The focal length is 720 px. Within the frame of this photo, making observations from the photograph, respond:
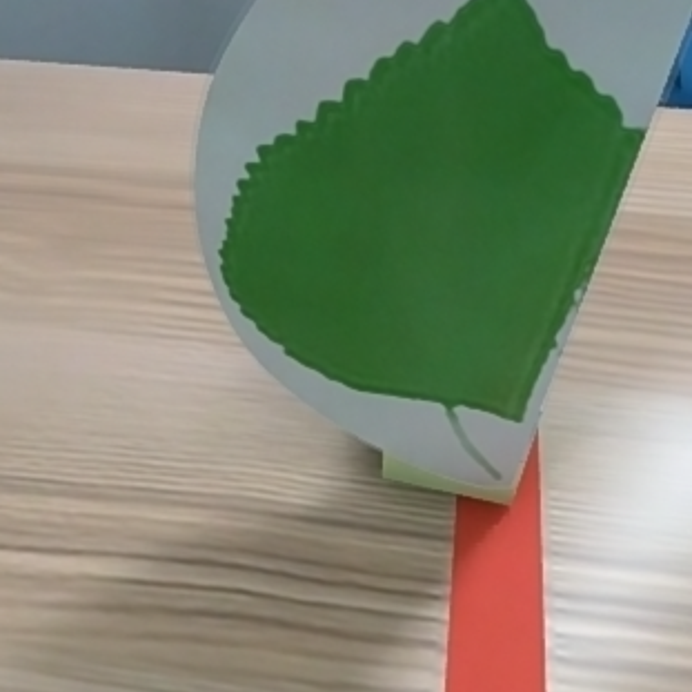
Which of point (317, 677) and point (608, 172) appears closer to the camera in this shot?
point (608, 172)

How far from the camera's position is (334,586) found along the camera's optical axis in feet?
0.525

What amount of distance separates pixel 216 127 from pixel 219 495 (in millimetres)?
98

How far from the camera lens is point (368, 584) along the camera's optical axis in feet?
0.526

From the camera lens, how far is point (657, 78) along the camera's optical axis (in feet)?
0.265

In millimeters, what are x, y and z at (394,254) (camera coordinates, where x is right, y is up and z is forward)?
(8, 15, 116)

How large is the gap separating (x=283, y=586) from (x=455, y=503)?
4.5 centimetres

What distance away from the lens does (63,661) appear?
15.0 centimetres

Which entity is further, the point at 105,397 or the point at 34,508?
the point at 105,397

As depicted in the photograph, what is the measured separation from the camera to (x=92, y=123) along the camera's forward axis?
28.4cm

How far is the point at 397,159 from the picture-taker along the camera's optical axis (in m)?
0.101

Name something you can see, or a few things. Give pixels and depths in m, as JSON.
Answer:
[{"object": "broad green leaf card", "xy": [426, 141], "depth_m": 0.097}]

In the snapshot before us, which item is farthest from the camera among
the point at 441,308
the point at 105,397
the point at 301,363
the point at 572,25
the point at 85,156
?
the point at 85,156

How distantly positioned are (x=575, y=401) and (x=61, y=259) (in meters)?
0.164

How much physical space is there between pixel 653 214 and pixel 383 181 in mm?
173

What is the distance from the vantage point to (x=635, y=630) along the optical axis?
0.153 m

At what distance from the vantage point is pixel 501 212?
0.104 meters

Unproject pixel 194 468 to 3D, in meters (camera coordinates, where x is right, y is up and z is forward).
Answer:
(-0.038, -0.030, 0.180)
